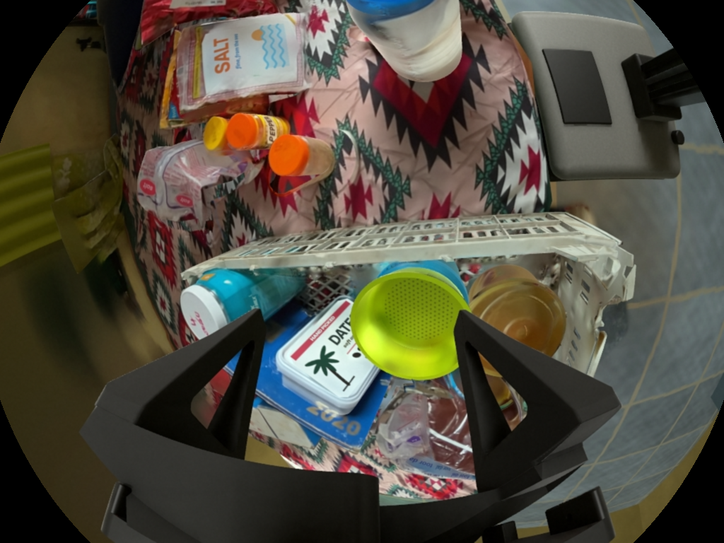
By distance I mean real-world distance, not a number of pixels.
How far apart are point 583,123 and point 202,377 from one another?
76.1 cm

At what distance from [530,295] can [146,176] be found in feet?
1.834

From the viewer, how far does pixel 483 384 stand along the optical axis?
9.4 cm

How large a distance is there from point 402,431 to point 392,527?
255 mm

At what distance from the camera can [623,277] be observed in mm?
124

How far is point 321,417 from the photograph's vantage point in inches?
10.82

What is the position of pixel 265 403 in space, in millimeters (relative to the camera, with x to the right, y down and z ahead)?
(-130, 177, 309)

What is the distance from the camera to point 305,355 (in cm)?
29.3

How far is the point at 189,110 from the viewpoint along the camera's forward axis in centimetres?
26.3

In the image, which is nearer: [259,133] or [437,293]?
[437,293]

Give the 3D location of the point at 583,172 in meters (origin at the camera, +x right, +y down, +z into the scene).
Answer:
(0.535, -0.240, 0.449)

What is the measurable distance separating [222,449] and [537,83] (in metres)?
0.786

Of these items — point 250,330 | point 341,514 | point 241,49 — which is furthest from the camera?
point 241,49

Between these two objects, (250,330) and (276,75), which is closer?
(250,330)

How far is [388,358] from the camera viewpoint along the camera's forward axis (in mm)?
266

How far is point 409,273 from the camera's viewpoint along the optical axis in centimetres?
21.0

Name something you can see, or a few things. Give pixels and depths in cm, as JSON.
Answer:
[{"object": "lime green bowl", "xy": [416, 348], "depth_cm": 27.8}, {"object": "white salt packet", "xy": [228, 66], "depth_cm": 24.9}]

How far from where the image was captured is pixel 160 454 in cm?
3.2
